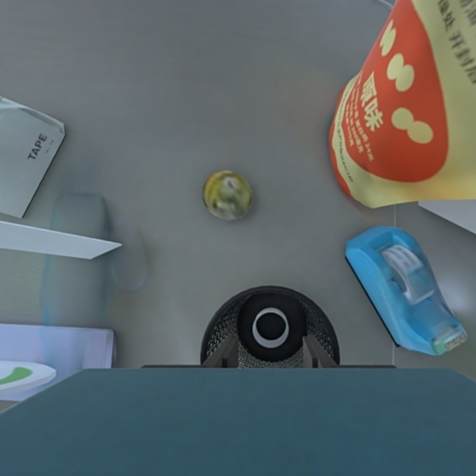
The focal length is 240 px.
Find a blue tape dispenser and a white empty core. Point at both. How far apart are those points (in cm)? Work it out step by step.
Blue tape dispenser: at (419, 328), depth: about 21.0 cm
White empty core: at (275, 343), depth: about 23.6 cm
Gap across the image: about 12.6 cm
Depth gap = 23.6 - 21.0 = 2.6 cm
Total distance = sqrt(gap across the image^2 + depth gap^2) = sqrt(12.6^2 + 2.6^2) = 12.9 cm
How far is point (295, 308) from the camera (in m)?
0.253
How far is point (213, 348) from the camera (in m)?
0.175
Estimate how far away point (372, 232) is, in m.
0.240
